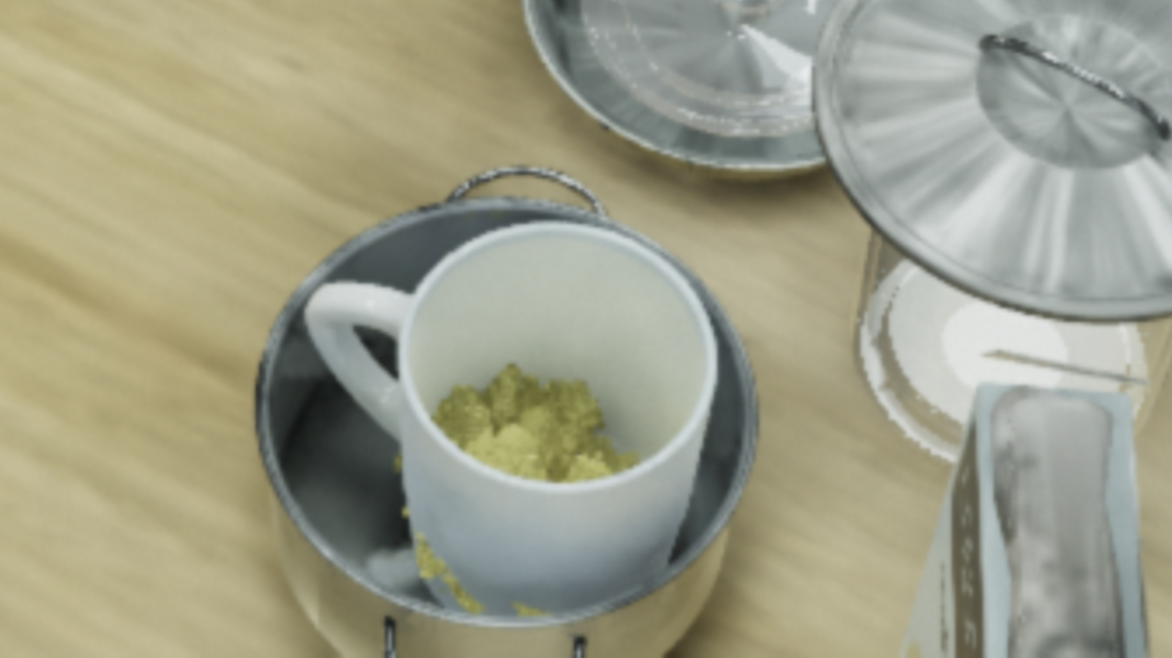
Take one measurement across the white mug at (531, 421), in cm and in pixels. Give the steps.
Actual size ≈ 7.7 cm
Edge pixels: (403, 462), (717, 362)
Size in pixels = √((717 − 403)² + (462 − 362)²) = 330 px
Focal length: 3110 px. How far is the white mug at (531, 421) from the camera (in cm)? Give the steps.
Depth = focal length × actual size ÷ size in pixels = 3110 × 7.7 ÷ 330 = 72.6 cm
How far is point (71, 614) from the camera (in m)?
0.76
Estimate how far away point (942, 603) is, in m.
0.65
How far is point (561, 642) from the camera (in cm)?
71.2
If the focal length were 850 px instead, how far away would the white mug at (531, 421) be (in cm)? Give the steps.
Depth = focal length × actual size ÷ size in pixels = 850 × 7.7 ÷ 330 = 19.8 cm
